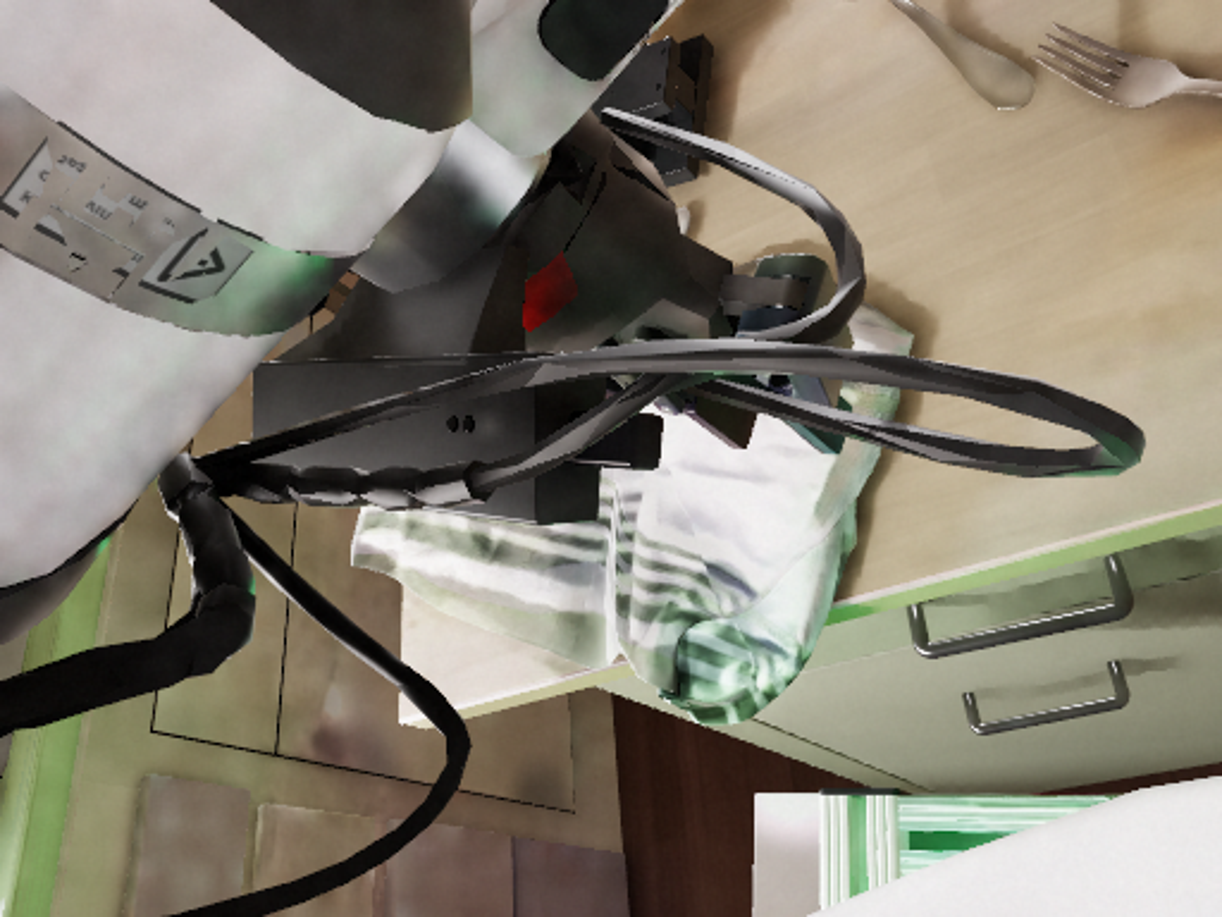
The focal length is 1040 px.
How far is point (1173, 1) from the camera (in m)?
0.50
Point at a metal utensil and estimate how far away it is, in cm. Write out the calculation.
Position in the image: (1151, 75)
Edge pixels: (1117, 104), (1133, 55)
Apparent size = √((1133 - 1117)² + (104 - 55)²) = 52 px
Real size ≈ 2.6 cm
Distance = focal length × real size / apparent size = 1040 × 2.6 / 52 = 52.0 cm
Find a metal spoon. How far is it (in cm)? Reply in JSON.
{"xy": [996, 70], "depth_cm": 53.6}
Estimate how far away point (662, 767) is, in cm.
153.3
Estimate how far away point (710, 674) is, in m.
0.50
